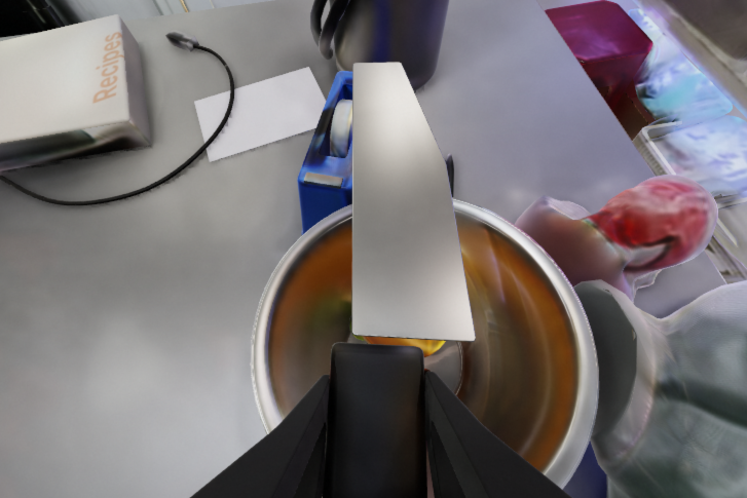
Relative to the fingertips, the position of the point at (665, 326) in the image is higher.
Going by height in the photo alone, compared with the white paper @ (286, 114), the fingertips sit lower.
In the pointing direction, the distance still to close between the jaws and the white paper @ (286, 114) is 33.1 cm.
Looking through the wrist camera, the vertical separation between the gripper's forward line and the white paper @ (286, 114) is 9.8 cm up.
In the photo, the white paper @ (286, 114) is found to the left of the gripper.
